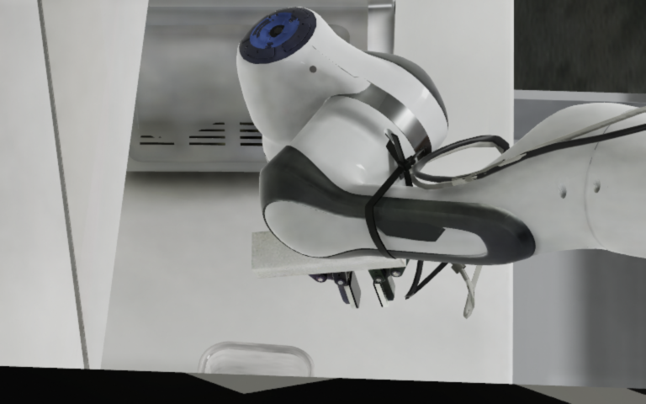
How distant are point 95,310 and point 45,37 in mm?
285

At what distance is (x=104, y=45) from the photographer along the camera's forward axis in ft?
5.301

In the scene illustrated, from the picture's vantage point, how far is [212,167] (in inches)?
101.42

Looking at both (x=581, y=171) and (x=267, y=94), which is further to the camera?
(x=267, y=94)

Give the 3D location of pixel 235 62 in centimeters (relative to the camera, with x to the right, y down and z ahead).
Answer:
(-8.4, -13.3, 245.3)

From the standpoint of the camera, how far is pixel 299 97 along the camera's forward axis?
2.108 m

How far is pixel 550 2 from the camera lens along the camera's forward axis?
13.286 feet

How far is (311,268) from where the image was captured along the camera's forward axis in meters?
2.183

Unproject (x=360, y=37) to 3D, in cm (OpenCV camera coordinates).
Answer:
(3.5, -15.5, 243.0)

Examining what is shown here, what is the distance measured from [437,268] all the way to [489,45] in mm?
567

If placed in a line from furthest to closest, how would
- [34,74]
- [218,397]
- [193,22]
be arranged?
[193,22] → [34,74] → [218,397]

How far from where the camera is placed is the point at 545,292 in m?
2.747

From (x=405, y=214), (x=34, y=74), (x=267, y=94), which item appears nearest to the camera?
(x=34, y=74)

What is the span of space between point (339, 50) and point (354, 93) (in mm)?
40

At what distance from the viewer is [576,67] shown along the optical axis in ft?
12.972

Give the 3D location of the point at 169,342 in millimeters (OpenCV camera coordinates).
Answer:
(-147, 134, 2464)

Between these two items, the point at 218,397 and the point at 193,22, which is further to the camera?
the point at 193,22

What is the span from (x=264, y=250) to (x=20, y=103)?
2.966 ft

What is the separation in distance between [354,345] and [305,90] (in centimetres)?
42.5

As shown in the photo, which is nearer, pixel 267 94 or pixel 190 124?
pixel 267 94

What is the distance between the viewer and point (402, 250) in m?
2.016

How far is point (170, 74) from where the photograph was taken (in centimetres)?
246.8

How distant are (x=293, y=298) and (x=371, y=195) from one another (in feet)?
1.662
